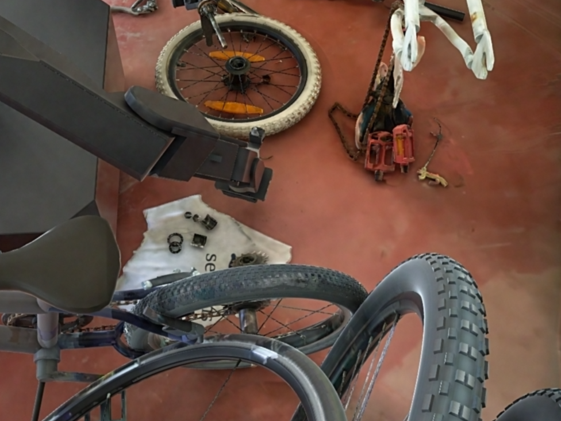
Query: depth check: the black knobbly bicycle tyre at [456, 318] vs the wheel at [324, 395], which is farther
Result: wheel
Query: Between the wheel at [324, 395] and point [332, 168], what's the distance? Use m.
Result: 0.80
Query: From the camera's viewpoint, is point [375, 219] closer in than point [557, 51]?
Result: yes
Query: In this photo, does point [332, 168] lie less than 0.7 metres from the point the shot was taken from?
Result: no
